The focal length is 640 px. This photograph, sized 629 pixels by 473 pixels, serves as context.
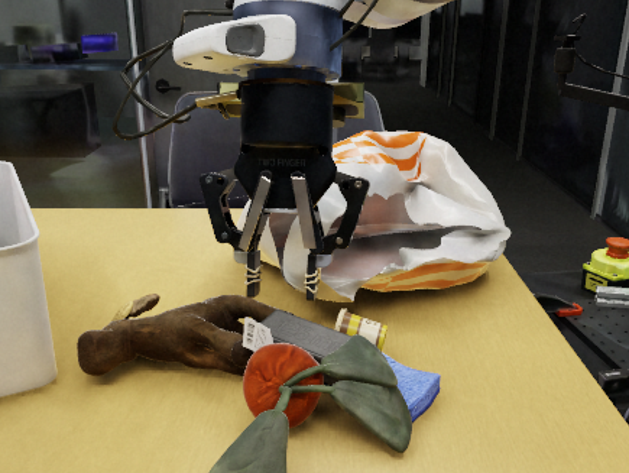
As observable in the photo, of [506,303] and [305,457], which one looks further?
[506,303]

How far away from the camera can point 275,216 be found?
3.345ft

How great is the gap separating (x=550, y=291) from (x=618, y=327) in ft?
0.55

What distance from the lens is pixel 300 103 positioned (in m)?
0.49

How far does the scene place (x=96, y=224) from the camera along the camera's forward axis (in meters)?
1.16

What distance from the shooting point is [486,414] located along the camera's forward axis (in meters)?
0.62

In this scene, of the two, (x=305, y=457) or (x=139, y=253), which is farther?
(x=139, y=253)

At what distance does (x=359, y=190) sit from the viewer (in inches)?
19.90

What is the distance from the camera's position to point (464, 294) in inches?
34.49

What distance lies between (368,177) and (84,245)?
1.633 feet

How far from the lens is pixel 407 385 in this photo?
2.047 ft

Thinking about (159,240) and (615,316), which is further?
(159,240)

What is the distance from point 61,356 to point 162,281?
0.726ft

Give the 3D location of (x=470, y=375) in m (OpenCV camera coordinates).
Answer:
(0.168, 0.149, 0.682)

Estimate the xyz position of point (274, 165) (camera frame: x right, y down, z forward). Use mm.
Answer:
(-33, -57, 515)

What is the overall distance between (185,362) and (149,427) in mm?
94

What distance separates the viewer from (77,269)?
3.145 ft
